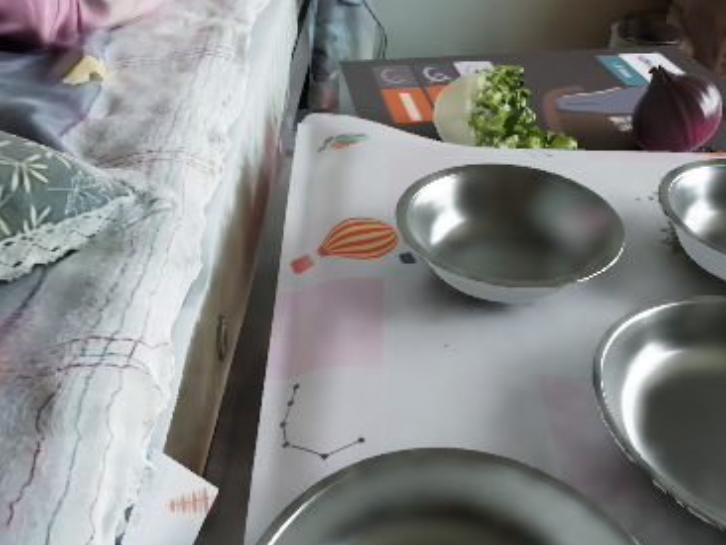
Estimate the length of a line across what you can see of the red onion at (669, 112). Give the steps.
Actual size ≈ 8.8 cm
Edge pixels: (636, 102), (718, 127)
Size in pixels = sqrt((718 - 636)^2 + (127 - 102)^2) = 86 px
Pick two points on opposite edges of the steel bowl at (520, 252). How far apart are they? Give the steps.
Actual size ≈ 15.6 cm
Edge pixels: (396, 224), (624, 243)
Size in pixels = sqrt((624 - 396)^2 + (243 - 224)^2) = 229 px
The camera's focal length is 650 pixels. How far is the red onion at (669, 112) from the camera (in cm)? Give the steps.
Distance from the camera = focal length * actual size / size in pixels = 650 * 8.8 / 86 = 66.5 cm
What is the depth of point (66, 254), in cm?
41.1
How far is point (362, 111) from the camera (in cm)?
80.1
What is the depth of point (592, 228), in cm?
47.6
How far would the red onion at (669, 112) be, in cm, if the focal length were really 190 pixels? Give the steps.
Distance from the camera = focal length * actual size / size in pixels = 190 * 8.8 / 86 = 19.4 cm
